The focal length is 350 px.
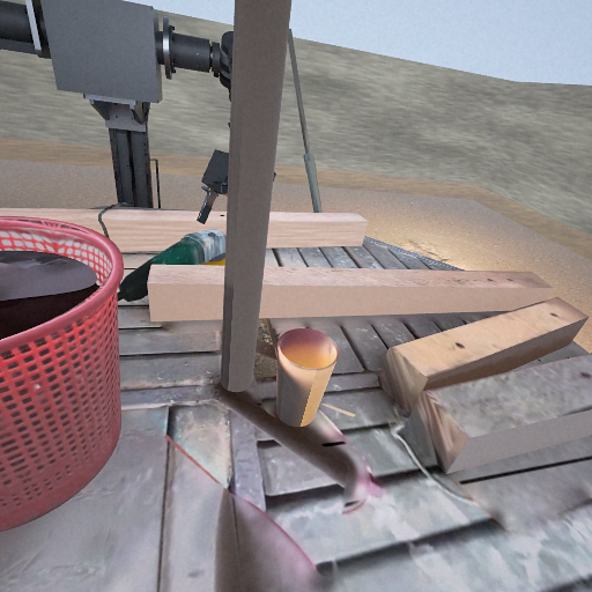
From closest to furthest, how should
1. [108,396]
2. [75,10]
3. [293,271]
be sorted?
[108,396] < [293,271] < [75,10]

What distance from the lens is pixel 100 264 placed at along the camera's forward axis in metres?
0.387

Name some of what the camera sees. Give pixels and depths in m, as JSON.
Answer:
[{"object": "thick wooden beam", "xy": [478, 288], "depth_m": 0.787}, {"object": "grey wooden beam", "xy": [510, 420], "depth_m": 0.447}, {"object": "light brown wooden beam", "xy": [516, 347], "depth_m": 0.602}, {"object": "grey pipe", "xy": [312, 180], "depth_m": 1.331}]

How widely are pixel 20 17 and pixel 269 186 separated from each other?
3.847ft

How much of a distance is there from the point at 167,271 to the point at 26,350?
0.395m

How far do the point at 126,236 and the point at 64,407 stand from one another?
1.978ft

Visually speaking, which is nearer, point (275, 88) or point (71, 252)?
point (275, 88)

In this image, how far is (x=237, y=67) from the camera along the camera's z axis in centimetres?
31.2

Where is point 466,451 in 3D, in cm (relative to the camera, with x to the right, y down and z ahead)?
(21.2, 19.3, 43.3)

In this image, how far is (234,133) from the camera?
34.1 centimetres

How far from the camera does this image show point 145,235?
0.832 meters

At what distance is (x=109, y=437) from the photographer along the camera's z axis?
15.40 inches

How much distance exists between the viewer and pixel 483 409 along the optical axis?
456 mm

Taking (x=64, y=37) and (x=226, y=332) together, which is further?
(x=64, y=37)

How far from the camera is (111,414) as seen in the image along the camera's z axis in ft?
1.255

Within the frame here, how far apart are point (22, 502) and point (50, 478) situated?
29mm

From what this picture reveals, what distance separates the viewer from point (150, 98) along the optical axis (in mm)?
1117

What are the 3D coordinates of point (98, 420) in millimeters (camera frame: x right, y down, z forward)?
(-201, 127, 355)
